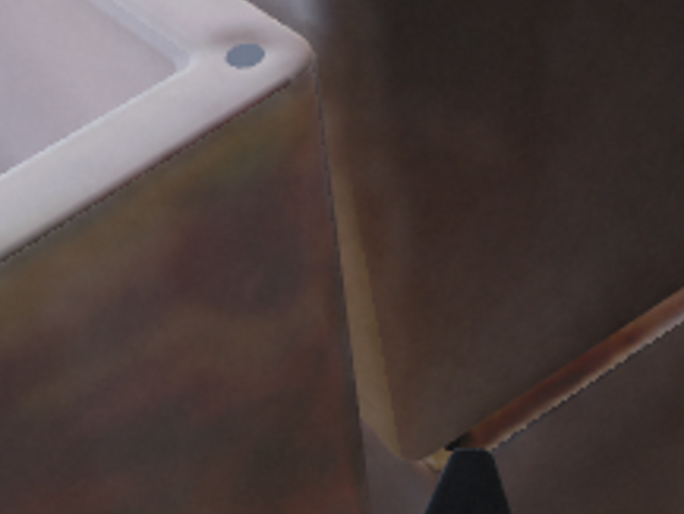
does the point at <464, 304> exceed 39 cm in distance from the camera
No.
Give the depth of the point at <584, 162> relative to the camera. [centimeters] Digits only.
23.5
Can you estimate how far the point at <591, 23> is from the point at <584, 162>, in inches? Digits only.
1.5
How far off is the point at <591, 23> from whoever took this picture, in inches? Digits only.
8.1
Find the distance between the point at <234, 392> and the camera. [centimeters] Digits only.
17.9
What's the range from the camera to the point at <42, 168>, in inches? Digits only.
5.6
